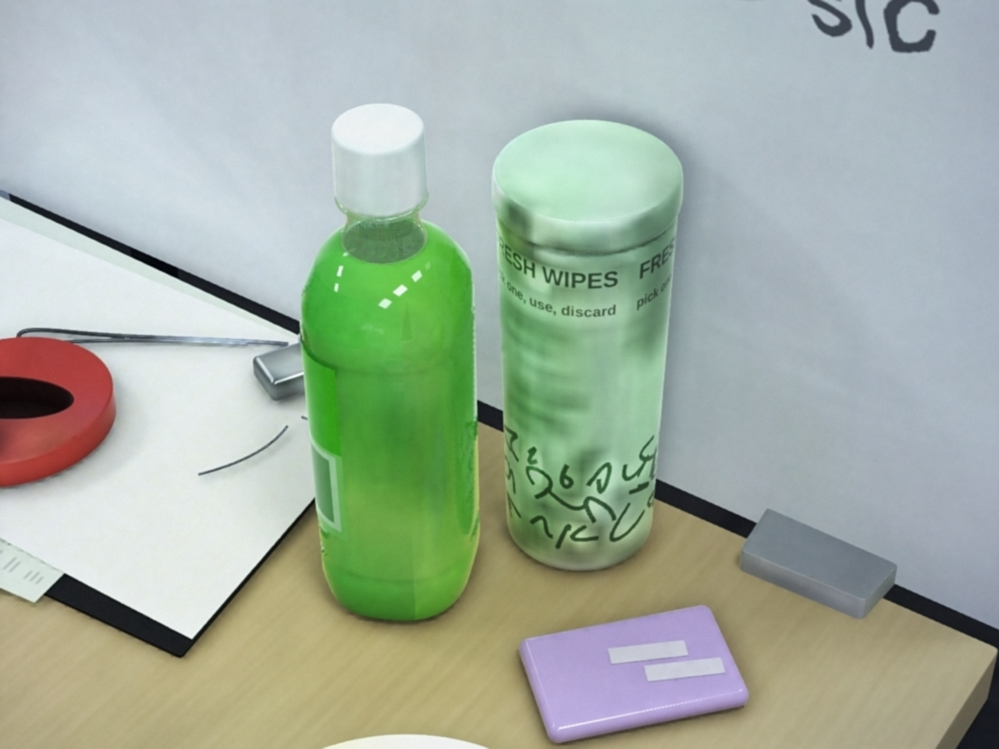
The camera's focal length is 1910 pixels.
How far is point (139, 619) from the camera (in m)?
0.75
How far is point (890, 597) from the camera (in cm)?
184.1
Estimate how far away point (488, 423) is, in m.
2.05
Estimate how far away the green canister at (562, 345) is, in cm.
72.9
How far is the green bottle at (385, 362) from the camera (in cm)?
71.8
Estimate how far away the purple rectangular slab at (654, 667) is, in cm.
74.1
